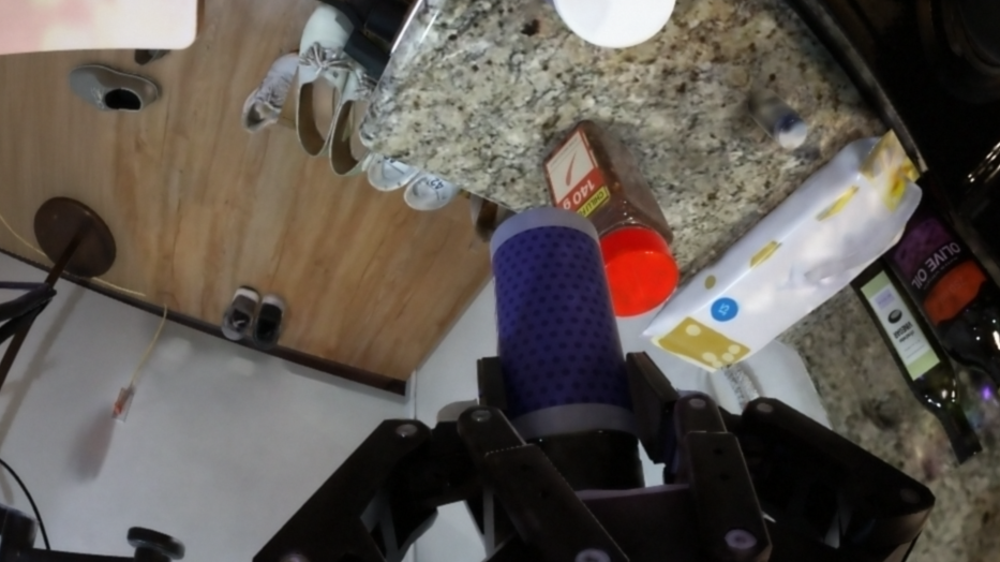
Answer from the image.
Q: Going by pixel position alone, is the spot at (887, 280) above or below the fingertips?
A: above
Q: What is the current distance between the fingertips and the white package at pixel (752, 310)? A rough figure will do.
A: about 0.37 meters
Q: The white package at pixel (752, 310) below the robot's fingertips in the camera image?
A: no
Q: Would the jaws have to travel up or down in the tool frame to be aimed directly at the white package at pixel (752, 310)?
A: down
